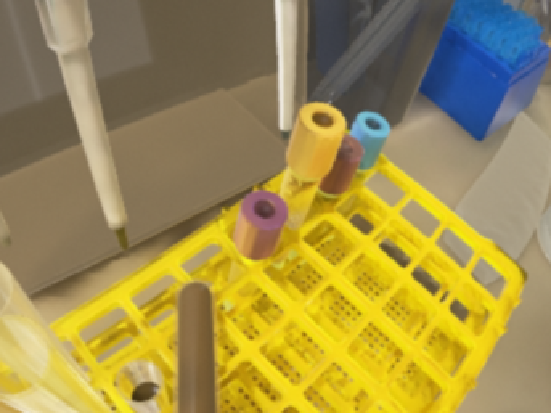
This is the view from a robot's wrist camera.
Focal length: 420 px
For the point at (159, 347) versus the point at (85, 286), the deeper object is the point at (85, 286).
The camera's distance to the point at (89, 34) comes out to 109 millimeters.
Relative to the camera, the point at (440, 148) sits at a depth of 303 millimeters.
The z-distance from the camera to the point at (434, 58) is 317 millimeters.
The range from the camera to the point at (405, 328) is 203 millimeters.
By my estimate, the point at (534, 68) is 309 millimeters from the camera.
